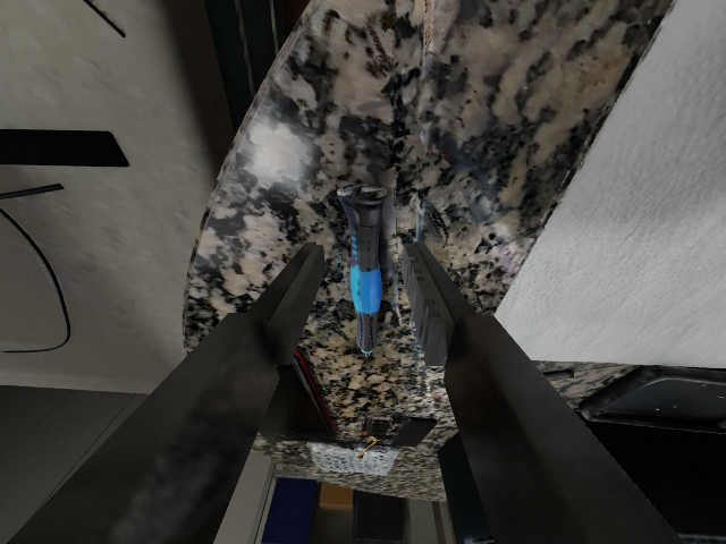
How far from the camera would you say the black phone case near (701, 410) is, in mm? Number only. 180
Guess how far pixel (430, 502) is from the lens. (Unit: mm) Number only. 1296
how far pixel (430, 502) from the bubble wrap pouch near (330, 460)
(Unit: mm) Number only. 1619
